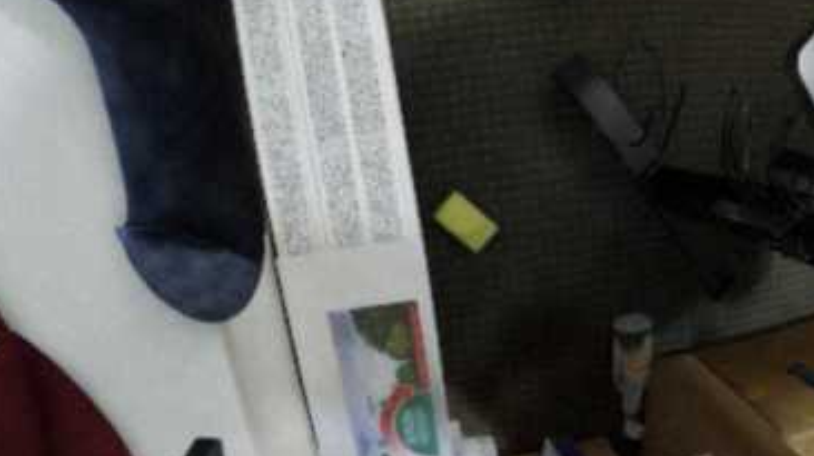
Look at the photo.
[request] In which direction and by how much should the end effector translate sideways to align with the surface at (161, 310)?
[reply] 11.6 centimetres left
[request] In which lateral direction, left or right, does the dark blue cloth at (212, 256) sit relative to the gripper?
[reply] left
[request] To aim at the dark blue cloth, must I shift up or down in what my camera sees?
[reply] up
[request] does the surface at (67, 301) fall within 50 centimetres of gripper tips
Answer yes or no.
[reply] yes
[request] lateral/vertical alignment correction for the surface at (310, 141)
[reply] 5.5 centimetres left, then 10.9 centimetres up
[request] How far in the gripper's pointing direction does the dark blue cloth lie beyond the fingertips?
[reply] 8.8 centimetres
[request] How much further along its pointing direction must the tool tip go to reach the level of the surface at (161, 310)?
[reply] 11.8 centimetres
[request] How much more must the gripper move forward for its fingers to be level with the surface at (310, 141)?
[reply] 27.6 centimetres
